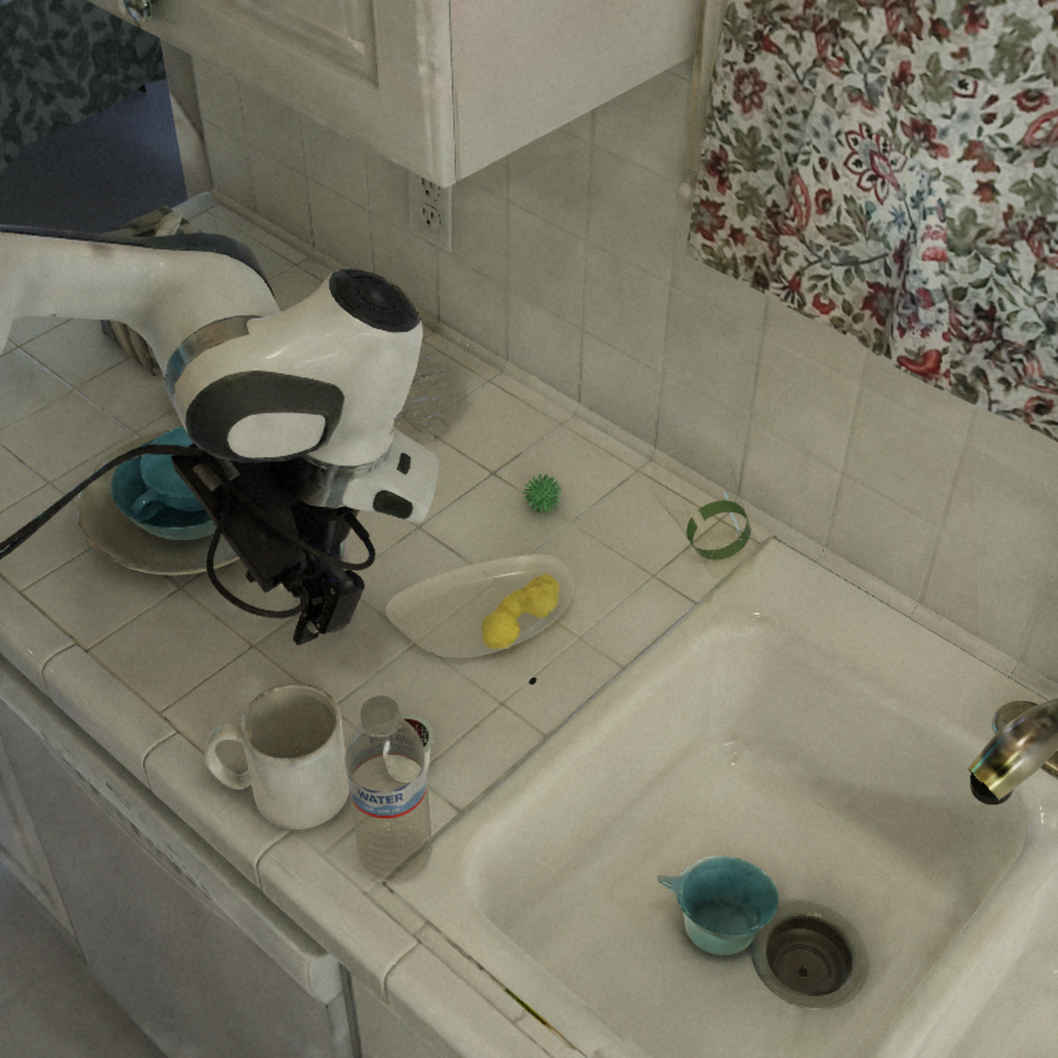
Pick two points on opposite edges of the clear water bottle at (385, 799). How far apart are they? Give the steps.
Actual size ~ 6.1 cm
Opposite edges: (351, 804), (428, 793)
Size in pixels = sqrt((428 - 351)**2 + (804 - 793)**2) = 78 px
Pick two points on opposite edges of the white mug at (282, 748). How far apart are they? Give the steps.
Actual size ~ 12.4 cm
Opposite edges: (248, 705), (334, 814)
Size in pixels = sqrt((334 - 248)**2 + (814 - 705)**2) = 139 px
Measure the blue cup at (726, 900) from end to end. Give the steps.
Actual size ~ 9.0 cm
Opposite edges: (702, 858), (750, 943)
Size in pixels = sqrt((750 - 702)**2 + (943 - 858)**2) = 98 px
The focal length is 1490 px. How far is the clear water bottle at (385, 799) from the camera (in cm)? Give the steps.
Depth = focal length * actual size / size in pixels = 1490 * 6.1 / 78 = 116.5 cm
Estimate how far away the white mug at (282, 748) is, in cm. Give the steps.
Depth = focal length * actual size / size in pixels = 1490 * 12.4 / 139 = 132.9 cm
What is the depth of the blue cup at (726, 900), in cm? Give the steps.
Depth = focal length * actual size / size in pixels = 1490 * 9.0 / 98 = 136.8 cm
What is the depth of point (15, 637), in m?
1.439
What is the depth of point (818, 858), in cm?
150.6
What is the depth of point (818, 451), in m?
1.453
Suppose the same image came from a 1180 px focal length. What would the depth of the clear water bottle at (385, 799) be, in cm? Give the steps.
Depth = focal length * actual size / size in pixels = 1180 * 6.1 / 78 = 92.3 cm
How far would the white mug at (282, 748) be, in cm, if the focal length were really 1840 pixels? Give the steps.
Depth = focal length * actual size / size in pixels = 1840 * 12.4 / 139 = 164.1 cm
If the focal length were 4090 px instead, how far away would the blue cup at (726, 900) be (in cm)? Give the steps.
Depth = focal length * actual size / size in pixels = 4090 * 9.0 / 98 = 375.6 cm
